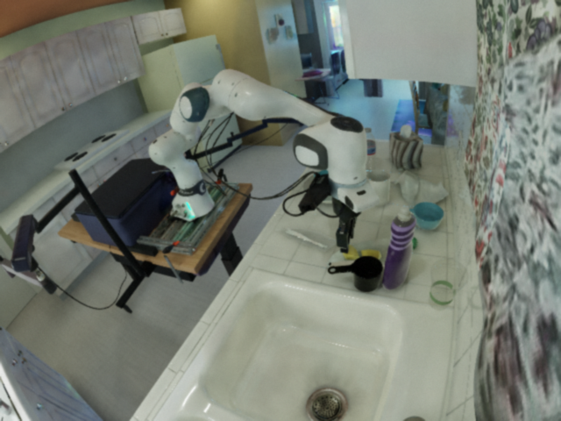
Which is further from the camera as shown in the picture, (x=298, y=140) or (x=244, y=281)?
(x=244, y=281)

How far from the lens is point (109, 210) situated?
109.3 centimetres

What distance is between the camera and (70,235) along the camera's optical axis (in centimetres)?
138.8

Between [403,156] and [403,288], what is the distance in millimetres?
608

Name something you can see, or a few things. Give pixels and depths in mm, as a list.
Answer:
- clear plastic cup (442, 293): 537 mm
- black cup (367, 274): 722 mm

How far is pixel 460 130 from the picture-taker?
81.0 cm

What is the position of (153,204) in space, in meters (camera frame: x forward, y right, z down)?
(1.263, -0.604, -0.027)

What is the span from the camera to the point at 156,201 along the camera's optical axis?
1279 mm

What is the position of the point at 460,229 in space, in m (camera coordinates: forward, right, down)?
(0.708, 0.522, 0.055)

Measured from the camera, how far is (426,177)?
1.038m

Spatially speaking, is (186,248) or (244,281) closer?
(244,281)

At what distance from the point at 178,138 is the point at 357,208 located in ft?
2.492

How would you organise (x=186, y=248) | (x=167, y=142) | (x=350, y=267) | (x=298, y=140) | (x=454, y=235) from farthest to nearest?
(x=186, y=248) > (x=167, y=142) > (x=454, y=235) > (x=350, y=267) > (x=298, y=140)

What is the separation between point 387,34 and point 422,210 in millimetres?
590

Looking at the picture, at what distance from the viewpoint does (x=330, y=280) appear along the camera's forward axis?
29.00 inches

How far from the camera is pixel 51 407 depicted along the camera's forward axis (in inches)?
26.31

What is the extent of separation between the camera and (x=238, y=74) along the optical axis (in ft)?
2.310

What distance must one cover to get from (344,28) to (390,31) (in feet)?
0.310
